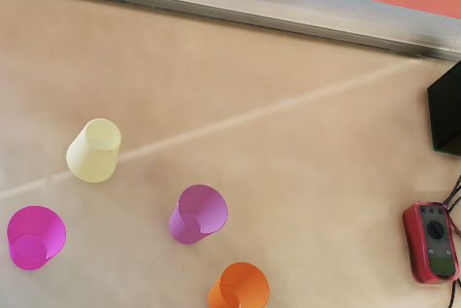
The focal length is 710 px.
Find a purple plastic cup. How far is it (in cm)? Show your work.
Position in the image: (197, 212)
Endpoints: (187, 244), (212, 187)
Apparent size = √((212 − 187)² + (244 − 187)²) = 62 px
Physical size ≈ 9.9 cm
Distance from the camera = focal length × physical size ÷ apparent size = 710 × 9.9 ÷ 62 = 113.4 cm
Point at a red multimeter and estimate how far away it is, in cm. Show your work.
Position in the image: (420, 238)
Endpoints: (423, 201), (437, 285)
Apparent size = √((437 − 423)² + (285 − 201)²) = 85 px
Physical size ≈ 14.6 cm
Distance from the camera = focal length × physical size ÷ apparent size = 710 × 14.6 ÷ 85 = 122.0 cm
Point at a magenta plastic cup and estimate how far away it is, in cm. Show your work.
Position in the image: (27, 233)
Endpoints: (36, 205), (36, 269)
Apparent size = 269 − 205 = 64 px
Physical size ≈ 8.9 cm
Distance from the camera = focal length × physical size ÷ apparent size = 710 × 8.9 ÷ 64 = 98.7 cm
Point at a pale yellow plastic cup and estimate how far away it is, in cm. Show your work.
Position in the image: (100, 158)
Endpoints: (74, 139), (116, 160)
Apparent size = √((116 − 74)² + (160 − 139)²) = 47 px
Physical size ≈ 6.8 cm
Distance from the camera = focal length × physical size ÷ apparent size = 710 × 6.8 ÷ 47 = 102.7 cm
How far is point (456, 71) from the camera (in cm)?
129.9
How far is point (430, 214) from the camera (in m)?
1.221
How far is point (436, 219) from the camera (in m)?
1.222
